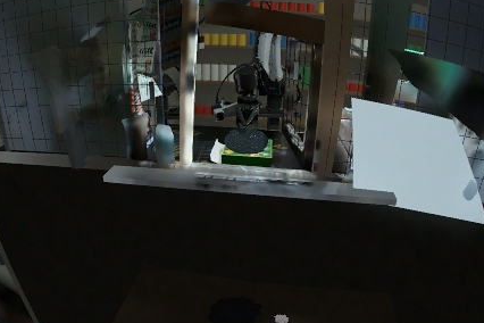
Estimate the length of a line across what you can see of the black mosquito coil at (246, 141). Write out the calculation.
Real size ≈ 12.4 cm
Edge pixels: (224, 141), (267, 141)
Apparent size = 267 - 224 = 43 px
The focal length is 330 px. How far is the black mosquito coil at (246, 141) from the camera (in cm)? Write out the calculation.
Depth = focal length × real size / apparent size = 330 × 12.4 / 43 = 95.2 cm
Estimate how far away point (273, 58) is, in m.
1.175
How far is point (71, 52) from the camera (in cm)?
82.6
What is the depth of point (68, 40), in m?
0.809
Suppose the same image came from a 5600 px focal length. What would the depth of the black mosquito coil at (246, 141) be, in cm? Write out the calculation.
Depth = focal length × real size / apparent size = 5600 × 12.4 / 43 = 1614.9 cm
